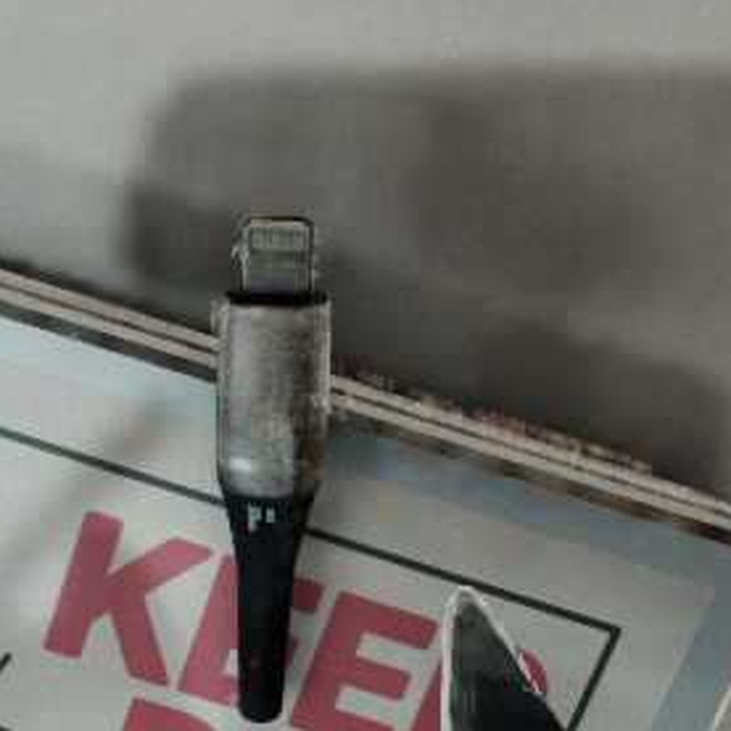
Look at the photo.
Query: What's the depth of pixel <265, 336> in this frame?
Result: 12.9cm
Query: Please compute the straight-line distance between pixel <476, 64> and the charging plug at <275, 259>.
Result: 3.5cm
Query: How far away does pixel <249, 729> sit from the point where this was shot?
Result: 15.0cm
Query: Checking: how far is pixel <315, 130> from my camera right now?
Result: 15.0cm
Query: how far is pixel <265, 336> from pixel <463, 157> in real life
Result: 3.5cm
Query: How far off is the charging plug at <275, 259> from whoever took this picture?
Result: 12.9cm
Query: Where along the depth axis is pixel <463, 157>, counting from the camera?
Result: 15.1cm
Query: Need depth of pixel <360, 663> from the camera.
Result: 14.7cm
